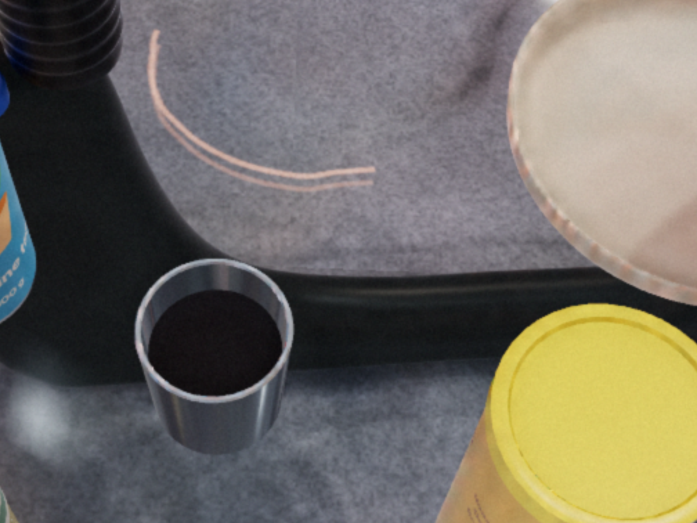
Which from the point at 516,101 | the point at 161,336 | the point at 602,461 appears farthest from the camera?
the point at 516,101

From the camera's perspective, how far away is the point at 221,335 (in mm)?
508

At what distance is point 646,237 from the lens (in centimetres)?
59.7

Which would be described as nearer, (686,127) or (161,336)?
(161,336)

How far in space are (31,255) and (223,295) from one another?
0.330 ft

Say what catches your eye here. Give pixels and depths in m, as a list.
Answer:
- yellow tea caddy (634, 421): 0.344 m

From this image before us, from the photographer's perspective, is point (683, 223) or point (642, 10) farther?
point (642, 10)

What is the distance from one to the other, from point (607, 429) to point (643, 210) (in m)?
0.280

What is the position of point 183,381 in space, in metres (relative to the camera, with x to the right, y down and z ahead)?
(-0.066, 0.048, 0.498)

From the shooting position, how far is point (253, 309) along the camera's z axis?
0.515 meters

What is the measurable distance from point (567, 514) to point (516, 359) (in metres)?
0.045

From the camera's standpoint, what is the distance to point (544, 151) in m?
0.616

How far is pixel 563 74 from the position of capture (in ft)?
2.099

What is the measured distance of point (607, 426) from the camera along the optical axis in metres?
0.343

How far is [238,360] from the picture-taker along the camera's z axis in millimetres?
504

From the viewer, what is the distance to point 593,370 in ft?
1.150

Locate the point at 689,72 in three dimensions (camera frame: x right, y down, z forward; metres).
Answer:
(0.175, -0.097, 0.645)

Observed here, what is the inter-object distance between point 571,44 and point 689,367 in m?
0.329
